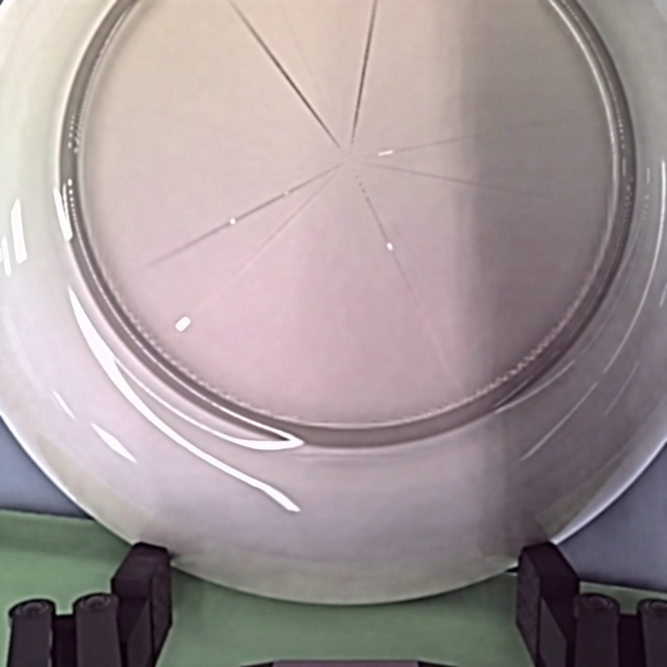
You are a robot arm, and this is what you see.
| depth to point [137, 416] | 15.0cm. |
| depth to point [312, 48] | 15.8cm. |
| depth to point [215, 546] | 15.5cm. |
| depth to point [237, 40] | 15.8cm. |
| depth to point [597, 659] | 12.0cm. |
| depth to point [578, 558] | 18.7cm. |
